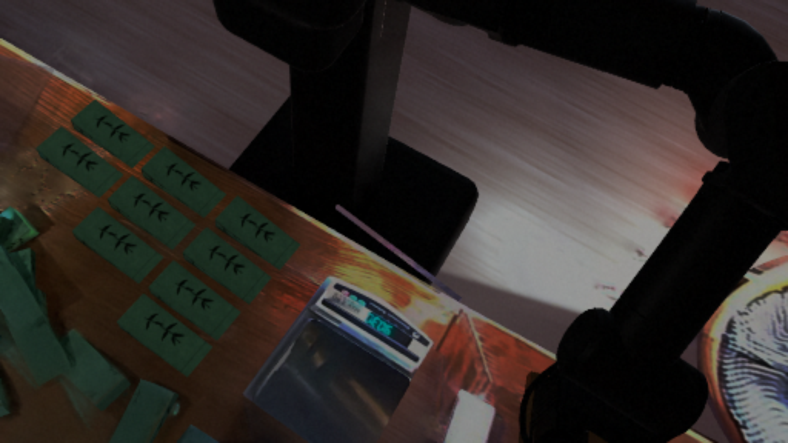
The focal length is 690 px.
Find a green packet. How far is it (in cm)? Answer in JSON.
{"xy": [233, 217], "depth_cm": 112.5}
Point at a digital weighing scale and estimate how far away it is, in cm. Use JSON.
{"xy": [328, 393], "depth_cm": 97.5}
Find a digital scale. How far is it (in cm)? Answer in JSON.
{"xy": [413, 343], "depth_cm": 104.8}
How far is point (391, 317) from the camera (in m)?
1.07
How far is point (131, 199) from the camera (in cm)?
112.2
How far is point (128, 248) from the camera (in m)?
1.09
